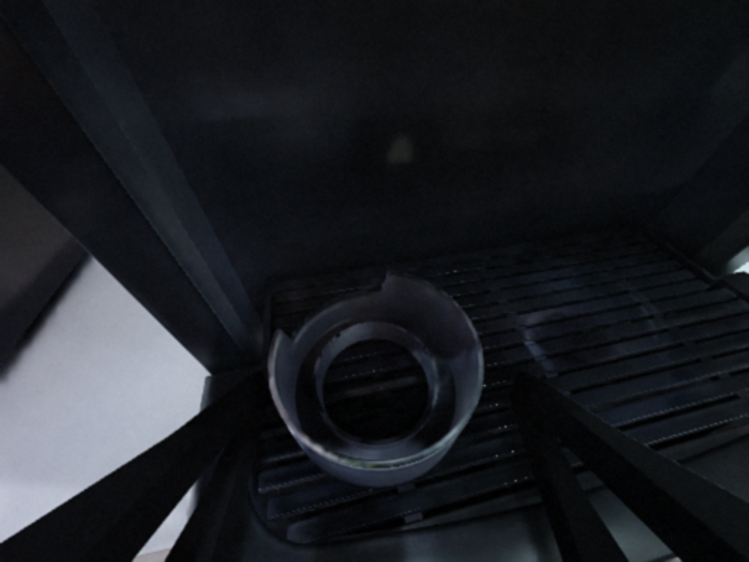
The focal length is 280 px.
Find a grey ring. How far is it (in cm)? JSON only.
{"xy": [433, 328], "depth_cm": 12.8}
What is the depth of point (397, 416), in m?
0.116
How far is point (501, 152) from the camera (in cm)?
13.6
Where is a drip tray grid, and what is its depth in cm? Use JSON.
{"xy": [619, 253], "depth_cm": 18.1}
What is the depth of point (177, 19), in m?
0.082
